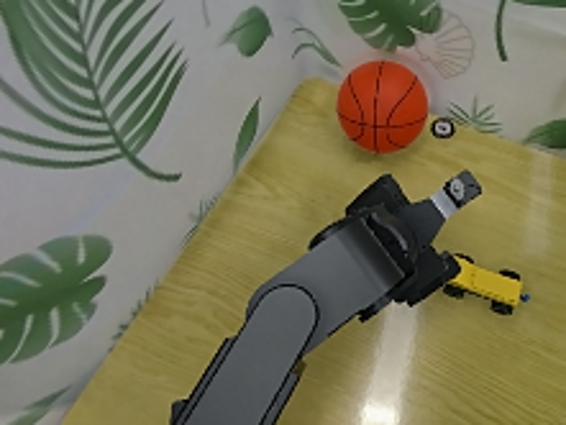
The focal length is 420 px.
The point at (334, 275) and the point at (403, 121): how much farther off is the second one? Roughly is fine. How much farther the point at (403, 121) is than the point at (334, 275) from the camera: 8in.
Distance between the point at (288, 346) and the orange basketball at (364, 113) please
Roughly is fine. The estimated distance from the orange basketball at (364, 113) to the point at (288, 346) is 13in.
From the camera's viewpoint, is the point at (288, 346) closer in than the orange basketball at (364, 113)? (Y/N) Y
